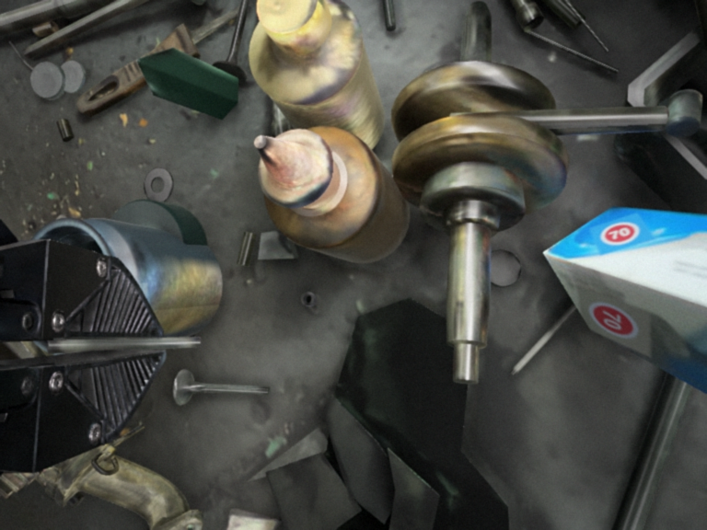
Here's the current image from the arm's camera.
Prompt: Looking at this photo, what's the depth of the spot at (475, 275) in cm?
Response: 23cm

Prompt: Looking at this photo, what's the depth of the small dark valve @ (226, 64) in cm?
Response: 32cm

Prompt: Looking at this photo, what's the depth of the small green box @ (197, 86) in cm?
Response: 30cm

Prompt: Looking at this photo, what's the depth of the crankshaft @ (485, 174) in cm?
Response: 23cm

